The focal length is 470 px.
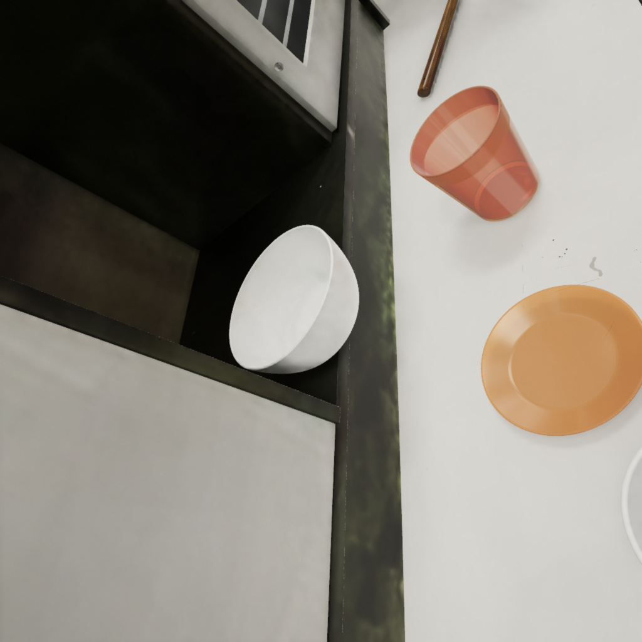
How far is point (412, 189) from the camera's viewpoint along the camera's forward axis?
0.486m

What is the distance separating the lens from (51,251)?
49.5cm

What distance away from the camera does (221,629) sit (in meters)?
0.217

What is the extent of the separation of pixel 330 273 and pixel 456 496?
0.177 meters

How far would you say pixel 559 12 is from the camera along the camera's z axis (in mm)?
429

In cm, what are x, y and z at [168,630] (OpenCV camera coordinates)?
(-6.5, 13.3, 20.1)

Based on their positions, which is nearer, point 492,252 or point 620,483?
point 620,483

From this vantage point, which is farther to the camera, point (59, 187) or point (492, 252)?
point (59, 187)

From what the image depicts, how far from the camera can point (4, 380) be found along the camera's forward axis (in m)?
0.188

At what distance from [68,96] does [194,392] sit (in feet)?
1.186

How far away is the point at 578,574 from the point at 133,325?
1.539ft

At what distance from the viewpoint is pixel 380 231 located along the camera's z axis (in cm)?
46.6

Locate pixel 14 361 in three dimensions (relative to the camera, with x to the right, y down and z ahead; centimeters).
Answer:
(-12.6, 1.7, 19.2)

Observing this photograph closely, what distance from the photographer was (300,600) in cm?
25.2

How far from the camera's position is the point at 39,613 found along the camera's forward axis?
17.2 cm

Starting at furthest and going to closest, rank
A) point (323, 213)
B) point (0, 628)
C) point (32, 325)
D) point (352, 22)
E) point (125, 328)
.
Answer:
point (352, 22), point (323, 213), point (125, 328), point (32, 325), point (0, 628)

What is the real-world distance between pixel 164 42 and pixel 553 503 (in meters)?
0.452
